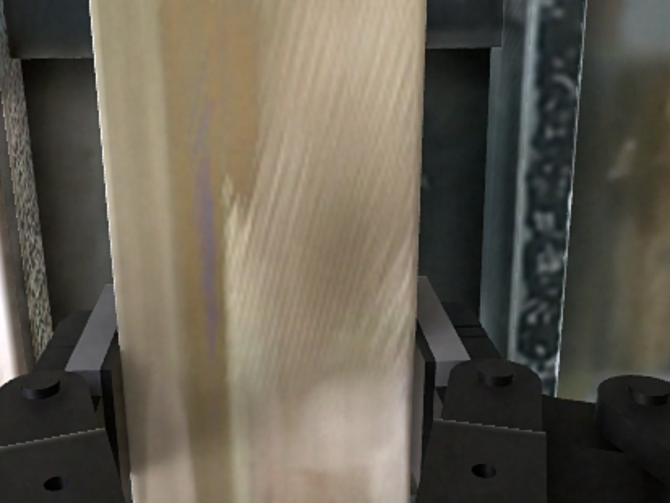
Operator: I'd like the distance from the camera to the wooden block at pixel (201,44).
Robot: About 11.3 centimeters
Operator: I'd like the distance from the camera to point (154,313).
Robot: About 12.5 centimeters
Operator: I'd like the distance from the camera to point (336,33).
Robot: About 11.4 centimeters
Operator: I'd like the distance from the camera to point (401,156).
Robot: About 12.0 centimeters
